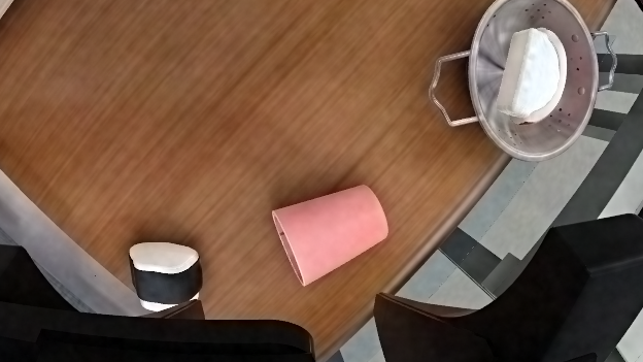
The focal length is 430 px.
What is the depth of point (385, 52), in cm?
23.5
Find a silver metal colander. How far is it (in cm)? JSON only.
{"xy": [486, 59], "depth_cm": 23.6}
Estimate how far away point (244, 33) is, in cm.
22.4
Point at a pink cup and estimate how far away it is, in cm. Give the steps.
Position in the image: (343, 220)
Edges: (319, 197), (347, 261)
Span in the image = √((347 - 319)² + (261 - 197)²) = 70 px
True span ≈ 3.7 cm
Distance = focal length · true span / span in the image = 430 · 3.7 / 70 = 22.7 cm
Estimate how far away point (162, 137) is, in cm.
22.7
